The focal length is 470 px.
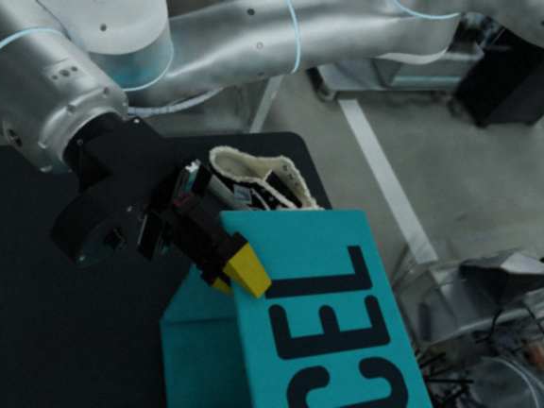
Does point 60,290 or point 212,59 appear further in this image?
point 60,290

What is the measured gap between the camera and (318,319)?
384 millimetres

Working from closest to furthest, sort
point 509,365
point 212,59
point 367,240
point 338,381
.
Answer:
point 338,381 → point 367,240 → point 212,59 → point 509,365

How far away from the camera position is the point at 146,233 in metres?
0.386

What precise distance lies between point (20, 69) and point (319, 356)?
0.321 m

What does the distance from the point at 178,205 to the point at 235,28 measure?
0.259 metres

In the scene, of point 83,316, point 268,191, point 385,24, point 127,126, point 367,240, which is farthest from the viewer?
point 268,191

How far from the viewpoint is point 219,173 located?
2.548 ft

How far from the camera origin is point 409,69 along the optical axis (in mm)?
2115

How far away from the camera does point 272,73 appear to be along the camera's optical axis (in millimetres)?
574

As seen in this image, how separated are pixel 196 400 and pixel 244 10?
1.558 ft

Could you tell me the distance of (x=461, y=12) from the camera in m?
0.569

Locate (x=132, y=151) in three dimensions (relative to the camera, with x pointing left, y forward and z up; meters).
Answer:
(0.111, 0.374, 0.042)

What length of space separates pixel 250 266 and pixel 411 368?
16.0 centimetres

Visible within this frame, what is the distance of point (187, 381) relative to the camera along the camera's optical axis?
23.53 inches

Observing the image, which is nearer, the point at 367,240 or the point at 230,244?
the point at 230,244

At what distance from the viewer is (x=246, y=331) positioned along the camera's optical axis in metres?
0.357

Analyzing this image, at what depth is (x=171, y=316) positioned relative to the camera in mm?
611

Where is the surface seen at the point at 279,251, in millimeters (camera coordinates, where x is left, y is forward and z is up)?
(-6, 406, -41)

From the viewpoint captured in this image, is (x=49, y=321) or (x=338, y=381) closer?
(x=338, y=381)

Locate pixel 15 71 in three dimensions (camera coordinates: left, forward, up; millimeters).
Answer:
(197, 362, 102)

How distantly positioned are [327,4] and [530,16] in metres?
0.232

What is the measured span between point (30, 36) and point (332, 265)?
0.313 meters
